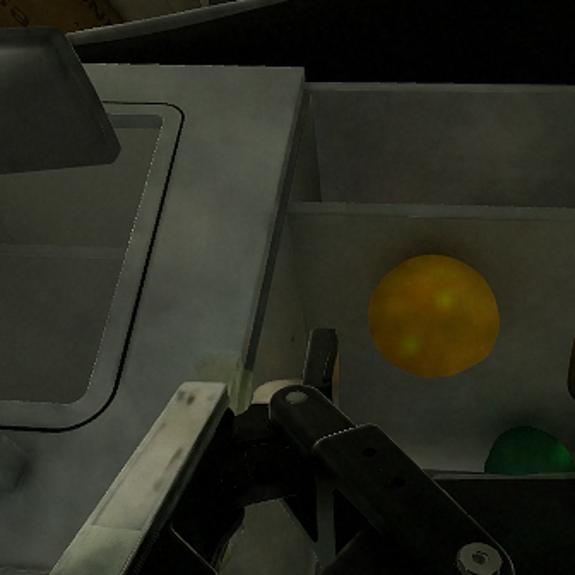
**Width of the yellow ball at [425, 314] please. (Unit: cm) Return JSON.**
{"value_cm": 6.3}

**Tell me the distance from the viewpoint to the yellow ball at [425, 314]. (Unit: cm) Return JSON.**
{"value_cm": 26.7}

